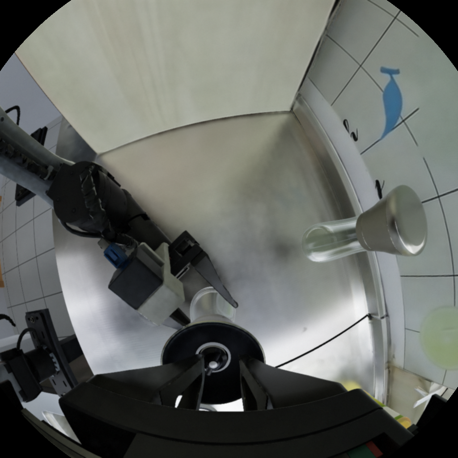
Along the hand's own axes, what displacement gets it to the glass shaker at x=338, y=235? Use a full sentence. To land the fingertips on the glass shaker at x=338, y=235, translate the gripper 13.4 centimetres to the right, 8.5 centimetres up and 9.8 centimetres forward.
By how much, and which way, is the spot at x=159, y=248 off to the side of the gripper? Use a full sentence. Compared with the fingertips, the spot at x=159, y=248 sits off to the side by 6.5 centimetres to the left.
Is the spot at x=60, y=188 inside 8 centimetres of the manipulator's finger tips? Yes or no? no
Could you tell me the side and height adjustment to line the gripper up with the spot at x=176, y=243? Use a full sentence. The gripper is lined up with the spot at x=176, y=243 once it moves 4.9 centimetres to the left and 7.6 centimetres up.
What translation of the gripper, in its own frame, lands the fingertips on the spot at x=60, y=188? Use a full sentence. The hand-frame displacement from the fingertips to the spot at x=60, y=188 is 14.8 centimetres to the left, 11.8 centimetres up and 1.3 centimetres forward.
